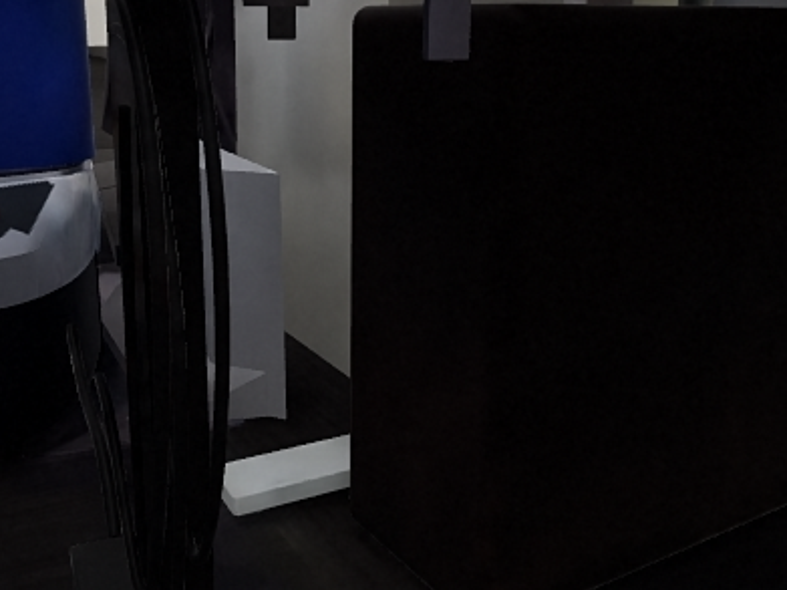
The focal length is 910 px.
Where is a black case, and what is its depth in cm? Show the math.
Pixel: (624, 182)
Opposite edges: (602, 585), (609, 4)
Apparent span = sqrt((609 - 602)^2 + (585 - 4)^2) = 581 px
Actual span ≈ 52.5 cm
Distance from the camera = focal length * actual span / apparent span = 910 * 52.5 / 581 = 82.2 cm
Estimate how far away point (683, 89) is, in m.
0.764
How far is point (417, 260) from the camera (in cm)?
79.7
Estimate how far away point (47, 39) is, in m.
1.094
